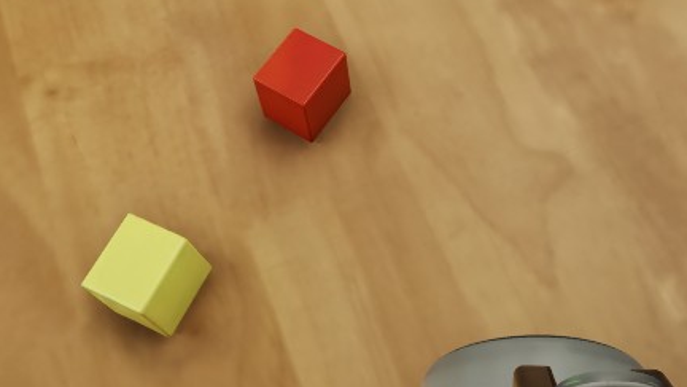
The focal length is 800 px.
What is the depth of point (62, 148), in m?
0.368
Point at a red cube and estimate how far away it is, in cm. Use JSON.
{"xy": [310, 74], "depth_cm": 34.5}
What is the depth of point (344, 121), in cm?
37.3
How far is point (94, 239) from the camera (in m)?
0.348
